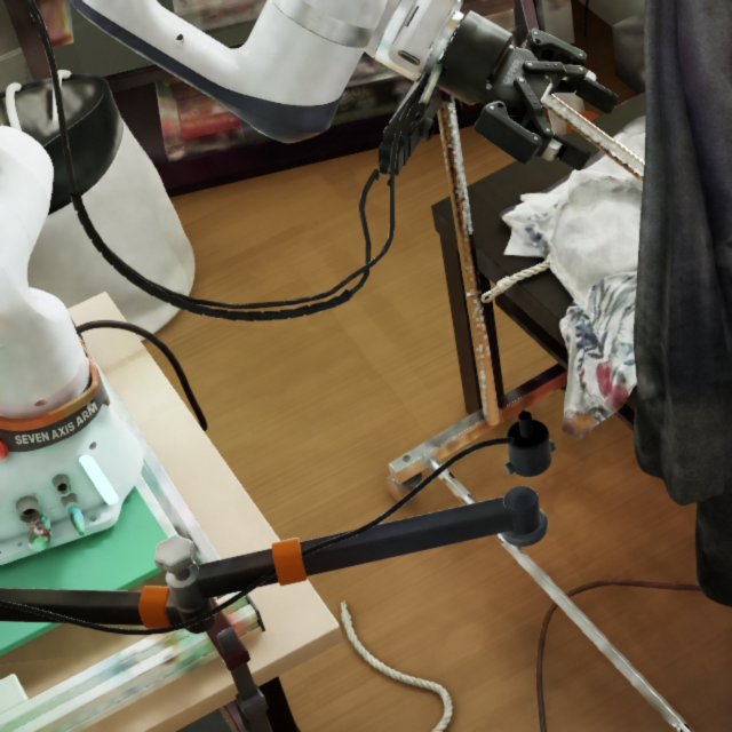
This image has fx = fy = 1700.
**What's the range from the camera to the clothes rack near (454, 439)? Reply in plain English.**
Estimated at 2.65 m.

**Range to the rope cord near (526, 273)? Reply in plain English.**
It's roughly 2.37 m from the lens.

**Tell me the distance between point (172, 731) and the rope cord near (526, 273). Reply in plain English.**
roughly 0.96 m

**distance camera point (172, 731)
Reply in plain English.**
Depth: 1.65 m.

